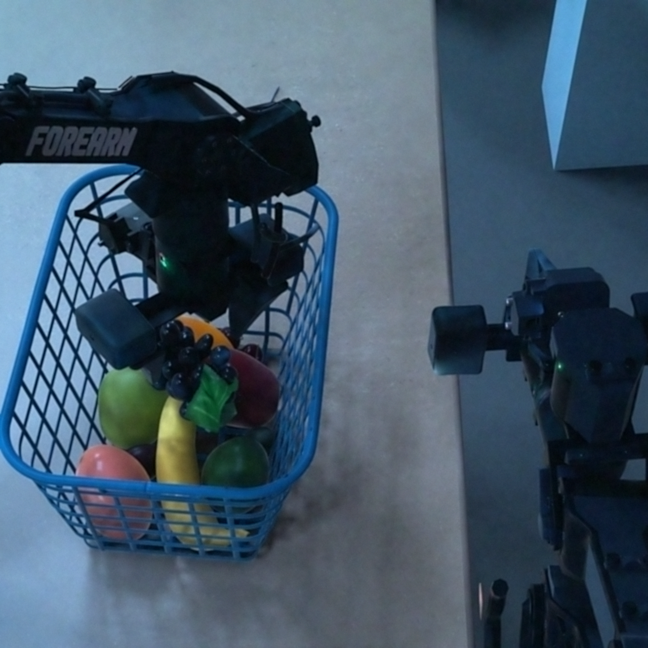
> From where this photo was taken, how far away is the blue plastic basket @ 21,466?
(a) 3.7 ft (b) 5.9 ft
a
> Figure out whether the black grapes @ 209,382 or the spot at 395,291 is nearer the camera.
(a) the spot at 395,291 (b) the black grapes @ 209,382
b
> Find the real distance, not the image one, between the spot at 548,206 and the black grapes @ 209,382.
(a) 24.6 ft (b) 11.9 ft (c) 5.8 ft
c
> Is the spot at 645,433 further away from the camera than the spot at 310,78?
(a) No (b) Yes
a
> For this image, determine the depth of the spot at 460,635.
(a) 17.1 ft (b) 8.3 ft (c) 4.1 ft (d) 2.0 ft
c
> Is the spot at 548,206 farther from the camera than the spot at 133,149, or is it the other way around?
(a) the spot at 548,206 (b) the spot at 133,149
a
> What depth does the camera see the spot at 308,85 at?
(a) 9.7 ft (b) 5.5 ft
b
